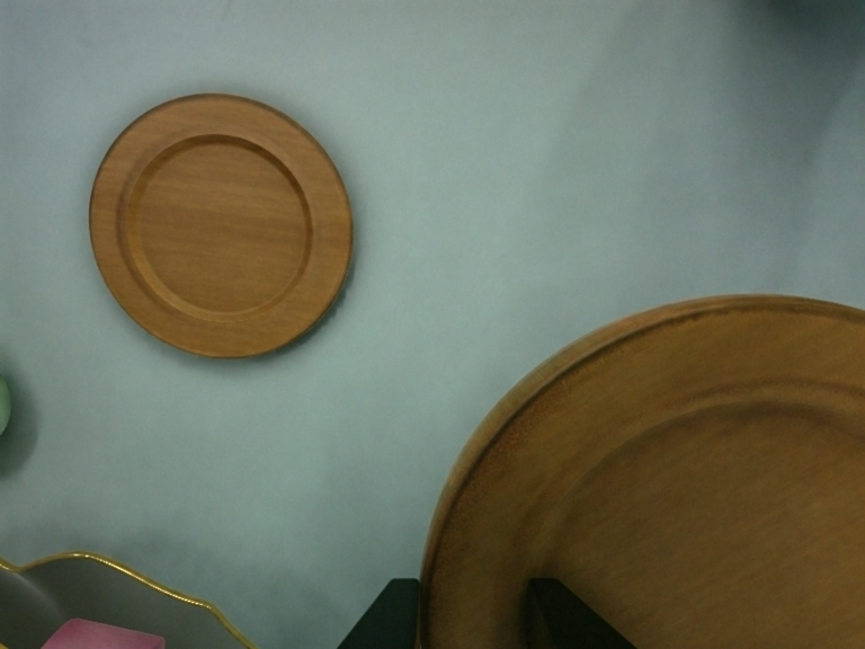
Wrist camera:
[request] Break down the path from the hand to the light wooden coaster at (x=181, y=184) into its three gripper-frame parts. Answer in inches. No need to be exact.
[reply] Move 4 inches to the left, 3 inches up and 4 inches forward.
